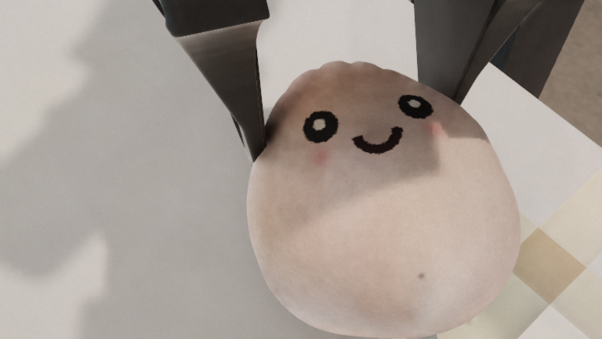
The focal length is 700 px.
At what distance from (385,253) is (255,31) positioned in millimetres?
76

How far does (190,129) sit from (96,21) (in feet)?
0.290

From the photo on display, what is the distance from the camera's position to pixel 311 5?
0.379 m

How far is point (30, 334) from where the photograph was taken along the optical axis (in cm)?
29.2

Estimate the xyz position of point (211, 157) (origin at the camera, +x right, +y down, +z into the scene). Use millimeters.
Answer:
(-42, -6, 333)

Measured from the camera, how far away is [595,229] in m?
0.310

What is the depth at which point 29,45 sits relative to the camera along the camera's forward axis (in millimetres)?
369

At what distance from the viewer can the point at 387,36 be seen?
1.204 ft

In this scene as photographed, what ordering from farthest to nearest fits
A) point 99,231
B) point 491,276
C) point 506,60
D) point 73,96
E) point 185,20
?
point 506,60, point 73,96, point 99,231, point 491,276, point 185,20

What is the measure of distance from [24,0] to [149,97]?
0.329 feet

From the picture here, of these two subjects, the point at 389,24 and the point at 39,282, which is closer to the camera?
the point at 39,282

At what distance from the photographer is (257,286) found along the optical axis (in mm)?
301

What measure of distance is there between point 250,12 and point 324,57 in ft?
0.721

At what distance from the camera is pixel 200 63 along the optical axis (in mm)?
178

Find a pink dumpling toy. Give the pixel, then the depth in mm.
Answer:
(374, 195), 205 mm

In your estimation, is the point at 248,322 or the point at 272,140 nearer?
the point at 272,140

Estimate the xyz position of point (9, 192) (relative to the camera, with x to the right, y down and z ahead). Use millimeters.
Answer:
(-135, 11, 325)

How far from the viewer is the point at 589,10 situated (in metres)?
1.339
